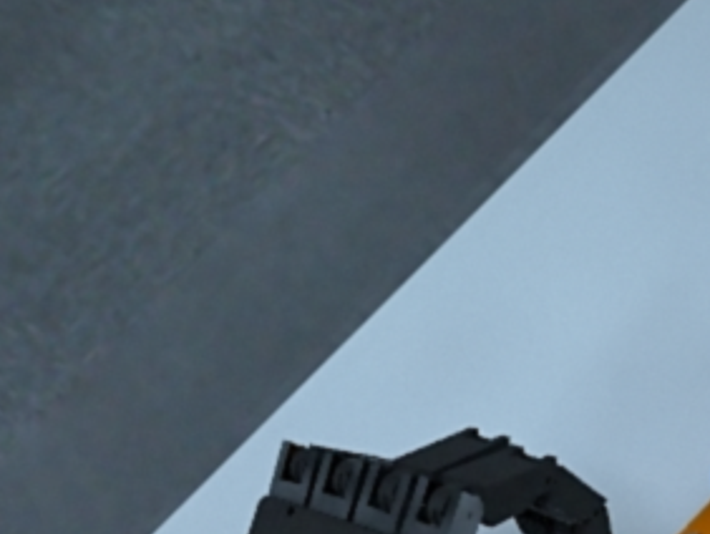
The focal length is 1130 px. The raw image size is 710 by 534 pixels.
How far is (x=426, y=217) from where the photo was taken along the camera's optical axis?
1.797 m

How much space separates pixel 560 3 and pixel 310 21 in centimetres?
44.2

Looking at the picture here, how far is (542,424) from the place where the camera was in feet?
2.628

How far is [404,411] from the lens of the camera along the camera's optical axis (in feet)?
2.761

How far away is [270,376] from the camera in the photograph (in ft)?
5.781

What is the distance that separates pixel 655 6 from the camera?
183.2 cm

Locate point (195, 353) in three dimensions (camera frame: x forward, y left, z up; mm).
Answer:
(1827, 255, -141)

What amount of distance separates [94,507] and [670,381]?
120.0 centimetres

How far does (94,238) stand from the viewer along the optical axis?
2.000 meters

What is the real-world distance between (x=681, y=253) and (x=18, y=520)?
1.308 m

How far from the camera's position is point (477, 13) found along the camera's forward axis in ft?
6.373

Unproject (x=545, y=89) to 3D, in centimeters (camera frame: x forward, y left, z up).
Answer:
(183.1, -30.4, 28.0)

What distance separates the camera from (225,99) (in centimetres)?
204.1

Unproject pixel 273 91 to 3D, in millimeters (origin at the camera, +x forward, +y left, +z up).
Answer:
(2013, 139, 298)

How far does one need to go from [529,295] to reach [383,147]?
105.9 cm

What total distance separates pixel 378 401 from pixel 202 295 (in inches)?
41.54

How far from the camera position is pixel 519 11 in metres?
1.916
